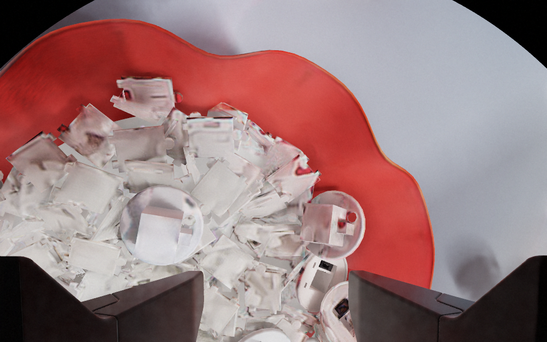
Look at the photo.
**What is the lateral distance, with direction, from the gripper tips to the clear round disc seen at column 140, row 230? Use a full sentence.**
To be in line with the clear round disc seen at column 140, row 230, the fingertips should slide 4.9 centimetres to the left.

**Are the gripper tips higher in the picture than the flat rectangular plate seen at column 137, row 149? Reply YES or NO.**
NO.

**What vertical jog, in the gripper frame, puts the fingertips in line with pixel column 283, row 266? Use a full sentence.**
The TCP, moving up or down in the end effector's frame to center on pixel column 283, row 266, needs to go 2.0 centimetres down.

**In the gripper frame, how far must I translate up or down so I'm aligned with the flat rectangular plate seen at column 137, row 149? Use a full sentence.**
The gripper's vertical error to the flat rectangular plate seen at column 137, row 149, expressed in its own frame, is 3.9 centimetres up.

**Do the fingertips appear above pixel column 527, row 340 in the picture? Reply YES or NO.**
YES.

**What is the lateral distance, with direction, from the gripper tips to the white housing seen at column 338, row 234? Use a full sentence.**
To be in line with the white housing seen at column 338, row 234, the fingertips should slide 2.8 centimetres to the right.

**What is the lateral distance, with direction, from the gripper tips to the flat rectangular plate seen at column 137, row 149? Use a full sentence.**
To be in line with the flat rectangular plate seen at column 137, row 149, the fingertips should slide 5.3 centimetres to the left.

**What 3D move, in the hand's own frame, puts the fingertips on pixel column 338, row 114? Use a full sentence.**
Measured from the fingertips in the gripper's own frame, pixel column 338, row 114 lies 2.6 centimetres to the right, 5.3 centimetres up and 5.5 centimetres forward.

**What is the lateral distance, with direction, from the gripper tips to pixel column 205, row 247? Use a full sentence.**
To be in line with pixel column 205, row 247, the fingertips should slide 3.0 centimetres to the left.

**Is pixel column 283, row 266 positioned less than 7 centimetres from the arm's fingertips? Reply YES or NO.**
NO

